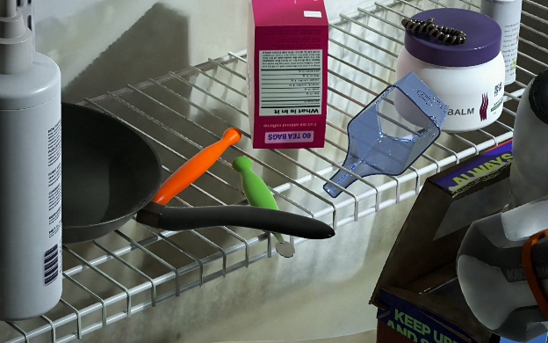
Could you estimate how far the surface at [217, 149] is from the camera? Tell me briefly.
Depth: 2.04 m.

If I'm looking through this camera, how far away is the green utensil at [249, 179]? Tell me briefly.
Its depth is about 1.99 m.

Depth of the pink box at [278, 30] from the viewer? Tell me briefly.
2.01 m from the camera.

